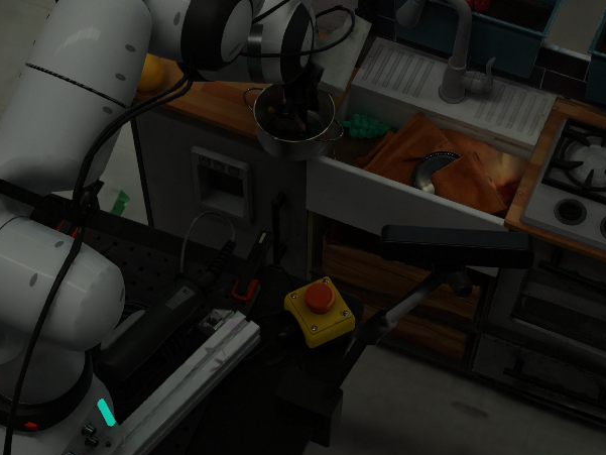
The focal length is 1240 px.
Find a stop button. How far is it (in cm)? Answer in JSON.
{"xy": [320, 327], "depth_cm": 161.1}
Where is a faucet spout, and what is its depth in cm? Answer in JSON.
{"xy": [410, 18], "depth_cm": 194.1}
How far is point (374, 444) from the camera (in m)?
2.36
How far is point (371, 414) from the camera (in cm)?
239.4
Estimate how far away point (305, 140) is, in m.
1.92
